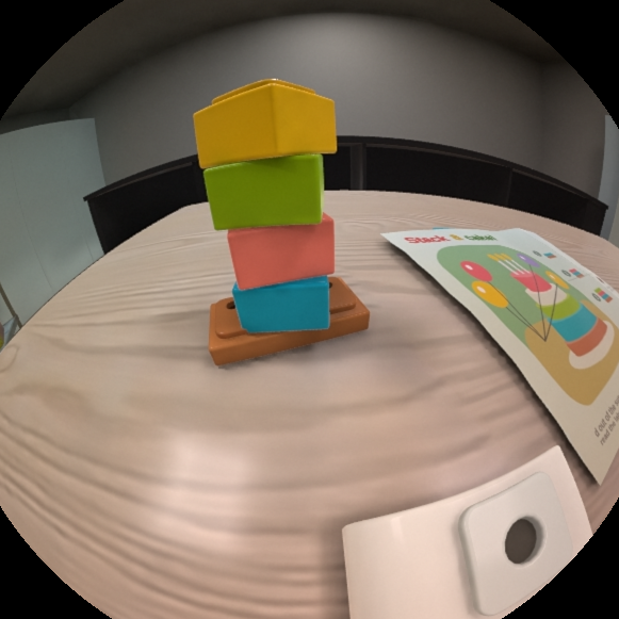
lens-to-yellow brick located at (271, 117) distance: 1.8 in.
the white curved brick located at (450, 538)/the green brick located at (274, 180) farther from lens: The green brick.
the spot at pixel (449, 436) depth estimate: 2.4 in.
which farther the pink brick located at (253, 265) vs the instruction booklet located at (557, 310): The instruction booklet.
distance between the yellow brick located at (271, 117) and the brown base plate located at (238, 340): 2.8 in.
